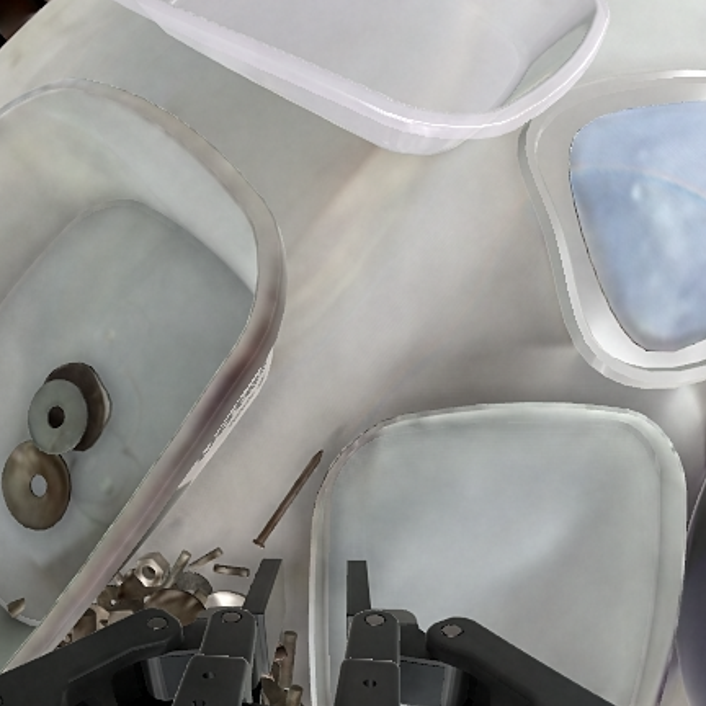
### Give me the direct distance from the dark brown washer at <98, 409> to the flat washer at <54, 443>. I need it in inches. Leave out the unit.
0.9

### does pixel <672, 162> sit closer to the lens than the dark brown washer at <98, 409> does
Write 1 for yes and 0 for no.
0

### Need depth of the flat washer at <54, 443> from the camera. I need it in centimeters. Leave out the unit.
14.8

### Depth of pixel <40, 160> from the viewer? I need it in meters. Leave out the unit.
0.139

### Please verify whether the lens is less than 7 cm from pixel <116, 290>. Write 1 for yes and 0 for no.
0

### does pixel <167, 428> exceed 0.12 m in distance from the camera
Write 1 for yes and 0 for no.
1

